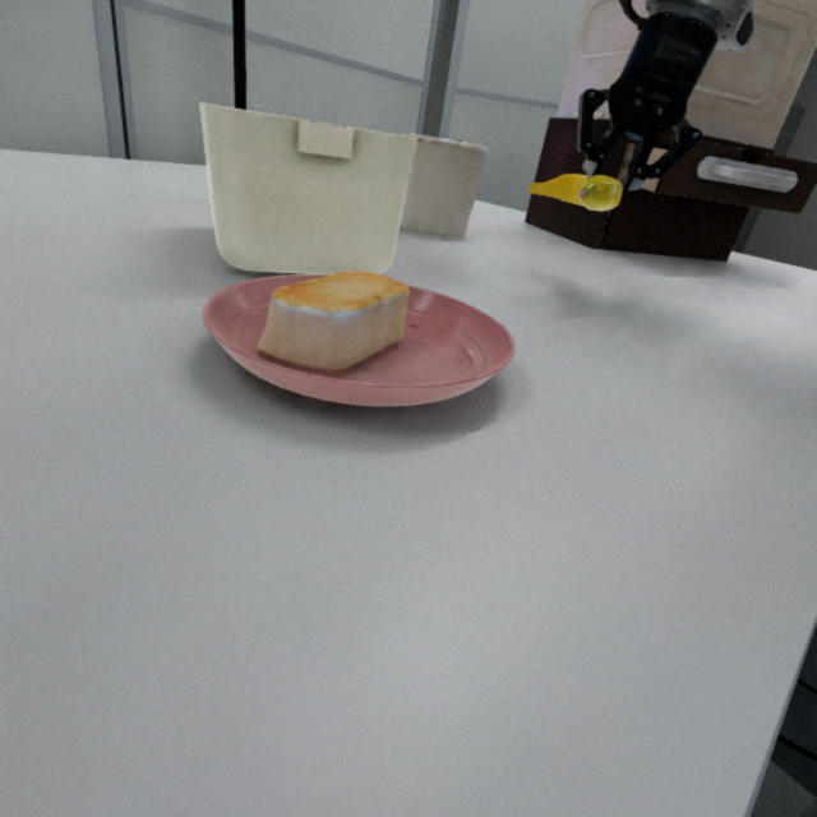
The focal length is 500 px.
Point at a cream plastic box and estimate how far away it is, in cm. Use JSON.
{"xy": [272, 170], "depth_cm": 42.5}
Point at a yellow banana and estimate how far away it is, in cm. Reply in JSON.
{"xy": [582, 190], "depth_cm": 48.9}
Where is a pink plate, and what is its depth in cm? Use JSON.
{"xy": [416, 373], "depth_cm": 31.9}
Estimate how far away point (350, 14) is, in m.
1.416
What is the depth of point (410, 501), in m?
0.215
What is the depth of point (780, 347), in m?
0.518
